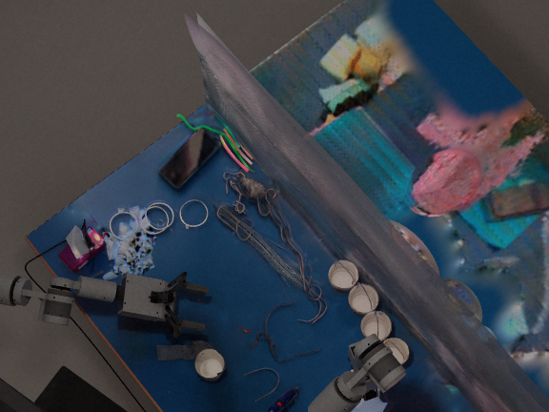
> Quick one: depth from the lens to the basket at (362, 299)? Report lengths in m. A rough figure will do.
3.6m
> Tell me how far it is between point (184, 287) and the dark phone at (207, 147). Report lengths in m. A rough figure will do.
0.5m
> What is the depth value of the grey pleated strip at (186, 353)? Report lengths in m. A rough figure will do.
3.5m
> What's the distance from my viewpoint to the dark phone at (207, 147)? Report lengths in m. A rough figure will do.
3.7m
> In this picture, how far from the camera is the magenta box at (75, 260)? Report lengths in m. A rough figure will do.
3.6m
